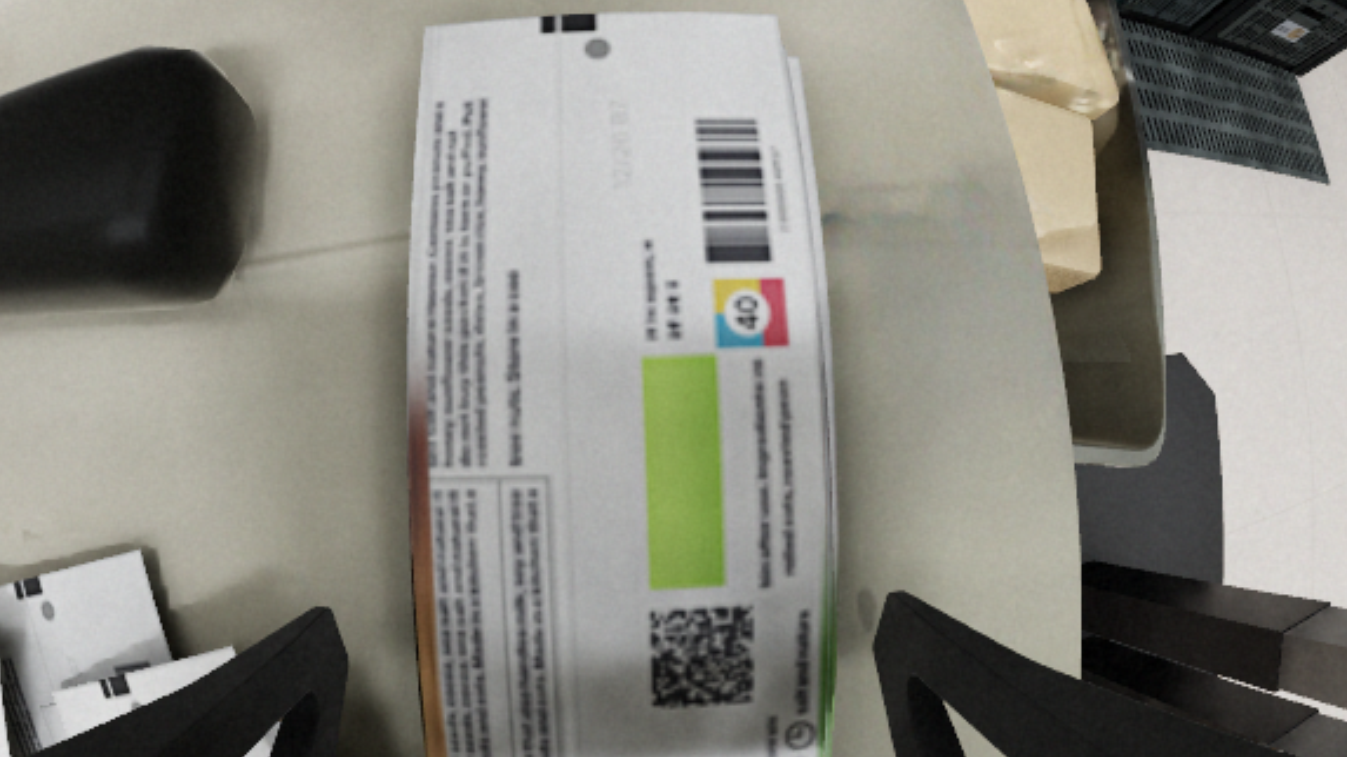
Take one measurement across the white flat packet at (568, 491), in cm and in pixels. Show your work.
Physical size ≈ 7.7 cm
Opposite edges: (411, 498), (824, 482)
Size in the image = √((824 - 411)² + (498 - 482)²) = 413 px
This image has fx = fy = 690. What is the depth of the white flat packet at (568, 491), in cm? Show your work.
Distance = focal length · physical size / size in the image = 690 · 7.7 / 413 = 12.9 cm
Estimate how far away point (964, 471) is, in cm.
14.3
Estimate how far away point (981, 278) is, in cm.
14.8
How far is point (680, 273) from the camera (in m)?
0.129
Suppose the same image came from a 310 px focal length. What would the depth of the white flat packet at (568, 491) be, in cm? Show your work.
Distance = focal length · physical size / size in the image = 310 · 7.7 / 413 = 5.8 cm
